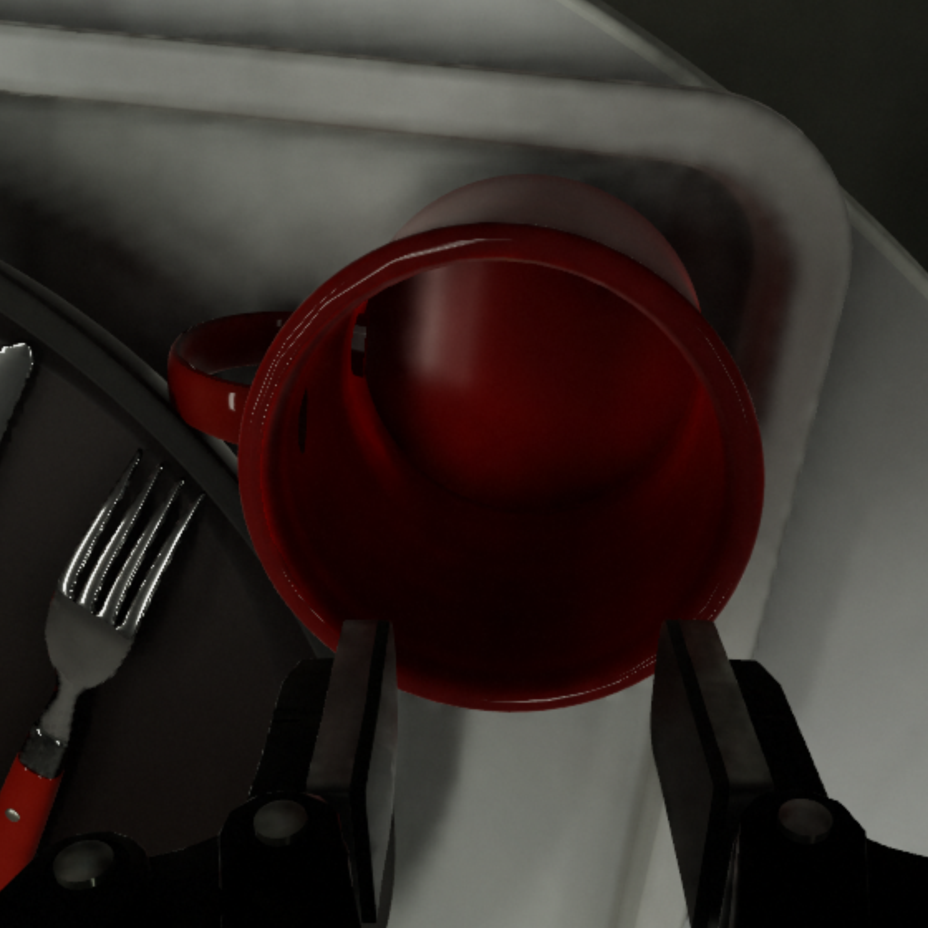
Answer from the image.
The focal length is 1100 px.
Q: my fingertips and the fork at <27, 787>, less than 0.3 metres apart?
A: yes
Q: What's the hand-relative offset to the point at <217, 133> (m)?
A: left: 0.063 metres / up: 0.052 metres / forward: 0.130 metres
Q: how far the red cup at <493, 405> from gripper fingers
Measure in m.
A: around 0.122 metres
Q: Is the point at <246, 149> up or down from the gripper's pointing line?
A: up
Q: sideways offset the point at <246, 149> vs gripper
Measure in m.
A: left: 0.057 metres
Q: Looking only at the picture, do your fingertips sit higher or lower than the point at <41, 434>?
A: lower
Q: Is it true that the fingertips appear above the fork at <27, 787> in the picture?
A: yes
